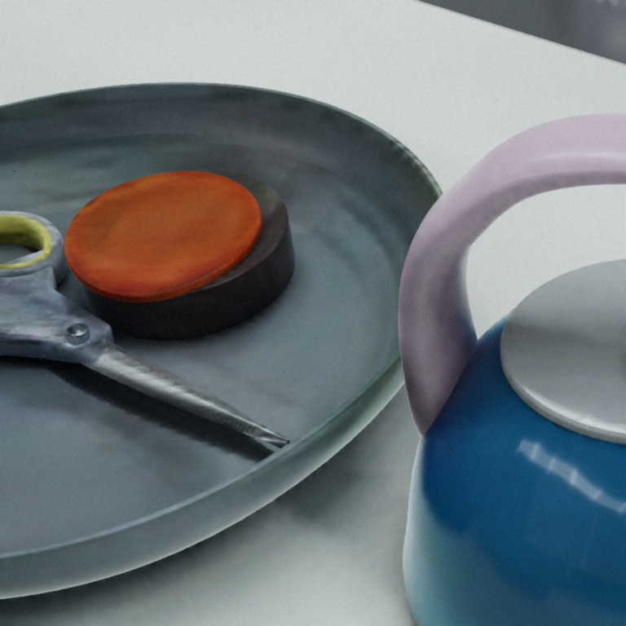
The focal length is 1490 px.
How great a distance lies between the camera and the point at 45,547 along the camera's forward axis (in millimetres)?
366

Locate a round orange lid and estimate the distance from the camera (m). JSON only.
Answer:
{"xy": [191, 251], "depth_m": 0.489}

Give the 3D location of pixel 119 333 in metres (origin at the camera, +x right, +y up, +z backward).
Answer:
(-0.064, -0.007, -0.494)

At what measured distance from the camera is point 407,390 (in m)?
0.368

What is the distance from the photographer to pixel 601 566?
0.321 metres

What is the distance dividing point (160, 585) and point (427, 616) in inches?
3.07

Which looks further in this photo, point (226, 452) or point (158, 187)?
point (158, 187)

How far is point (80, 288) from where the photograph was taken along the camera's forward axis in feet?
1.704

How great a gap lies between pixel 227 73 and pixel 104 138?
9.6 centimetres

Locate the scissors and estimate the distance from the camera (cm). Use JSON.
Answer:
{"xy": [24, 316], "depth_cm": 48.8}

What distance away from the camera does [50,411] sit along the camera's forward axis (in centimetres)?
46.4

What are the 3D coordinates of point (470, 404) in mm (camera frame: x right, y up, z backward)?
(37, -22, -351)

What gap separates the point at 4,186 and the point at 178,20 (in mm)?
171

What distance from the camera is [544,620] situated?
33.0cm

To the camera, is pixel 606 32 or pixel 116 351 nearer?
pixel 116 351

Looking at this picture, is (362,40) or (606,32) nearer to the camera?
(362,40)

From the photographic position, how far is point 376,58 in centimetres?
64.8

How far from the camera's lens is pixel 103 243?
19.67 inches

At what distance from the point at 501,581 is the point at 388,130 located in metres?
0.291
